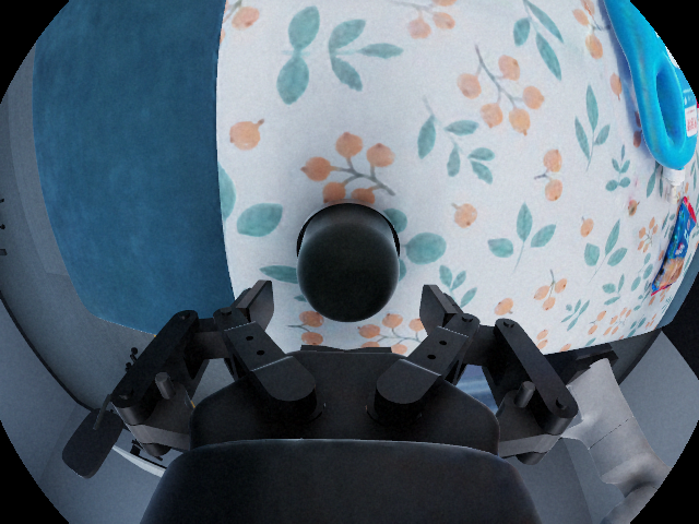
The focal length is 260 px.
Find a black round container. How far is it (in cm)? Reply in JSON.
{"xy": [368, 271], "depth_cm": 15.5}
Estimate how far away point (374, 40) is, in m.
0.142
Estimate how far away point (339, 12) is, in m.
0.130
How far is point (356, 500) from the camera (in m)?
0.018
